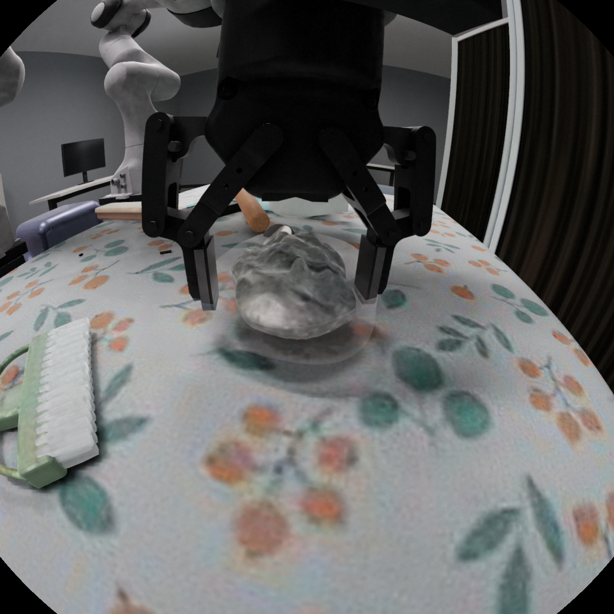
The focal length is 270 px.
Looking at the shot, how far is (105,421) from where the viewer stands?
3.73 inches

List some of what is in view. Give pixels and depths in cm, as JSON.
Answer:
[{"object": "green brush", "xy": [58, 397], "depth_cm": 8.2}]

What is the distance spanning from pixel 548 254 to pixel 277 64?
28.23 inches

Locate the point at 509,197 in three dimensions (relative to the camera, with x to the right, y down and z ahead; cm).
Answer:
(53.9, -29.2, 54.6)

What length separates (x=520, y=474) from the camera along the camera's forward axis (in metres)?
0.08

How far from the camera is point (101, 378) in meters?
0.12

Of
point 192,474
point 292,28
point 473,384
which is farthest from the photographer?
point 473,384

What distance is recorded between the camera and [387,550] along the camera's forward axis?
0.06 meters

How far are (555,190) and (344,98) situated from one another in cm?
67.4

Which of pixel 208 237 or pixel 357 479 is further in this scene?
pixel 208 237

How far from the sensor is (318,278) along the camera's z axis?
0.16m

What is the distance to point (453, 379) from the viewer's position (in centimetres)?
13.3

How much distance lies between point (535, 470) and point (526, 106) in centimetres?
80.9

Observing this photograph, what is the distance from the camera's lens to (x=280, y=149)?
103mm

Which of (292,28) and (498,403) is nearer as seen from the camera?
(292,28)

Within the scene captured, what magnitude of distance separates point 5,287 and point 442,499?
454 millimetres

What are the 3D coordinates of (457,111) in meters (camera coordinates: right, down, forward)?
(0.858, -1.115, 1.107)

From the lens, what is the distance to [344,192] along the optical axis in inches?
5.49
